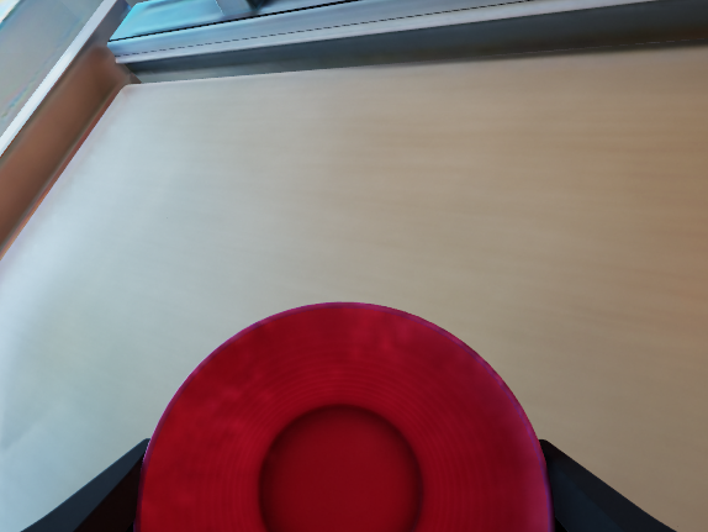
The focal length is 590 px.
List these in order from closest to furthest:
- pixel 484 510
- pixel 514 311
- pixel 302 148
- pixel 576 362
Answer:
pixel 484 510, pixel 576 362, pixel 514 311, pixel 302 148

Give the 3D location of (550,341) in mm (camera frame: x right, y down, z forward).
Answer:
(108, 42, 326)

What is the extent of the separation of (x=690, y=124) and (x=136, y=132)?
22.52 inches

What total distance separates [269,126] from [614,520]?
0.523 m

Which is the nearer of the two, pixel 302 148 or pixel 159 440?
pixel 159 440

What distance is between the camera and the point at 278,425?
0.583 ft

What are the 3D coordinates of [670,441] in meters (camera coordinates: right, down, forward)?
(0.146, 0.081, 0.274)

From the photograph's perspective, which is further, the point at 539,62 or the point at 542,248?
the point at 539,62

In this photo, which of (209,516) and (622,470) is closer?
(209,516)

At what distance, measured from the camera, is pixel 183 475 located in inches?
4.77

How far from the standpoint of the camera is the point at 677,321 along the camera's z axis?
0.988 feet

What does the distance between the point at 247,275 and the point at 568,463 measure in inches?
15.10

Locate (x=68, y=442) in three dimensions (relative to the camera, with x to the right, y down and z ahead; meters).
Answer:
(-0.232, 0.143, 0.464)

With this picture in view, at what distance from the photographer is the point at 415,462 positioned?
0.602ft

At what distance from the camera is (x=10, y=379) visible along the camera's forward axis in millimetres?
548

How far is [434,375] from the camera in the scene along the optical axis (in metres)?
0.133

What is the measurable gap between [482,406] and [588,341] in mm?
216

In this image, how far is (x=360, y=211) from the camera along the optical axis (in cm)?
44.7

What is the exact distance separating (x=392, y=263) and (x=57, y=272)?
0.398m

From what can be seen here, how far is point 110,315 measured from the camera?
0.527m

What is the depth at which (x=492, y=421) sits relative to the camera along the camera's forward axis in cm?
12.3

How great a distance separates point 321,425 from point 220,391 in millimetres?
68

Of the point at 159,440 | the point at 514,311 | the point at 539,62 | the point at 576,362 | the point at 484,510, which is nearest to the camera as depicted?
the point at 159,440
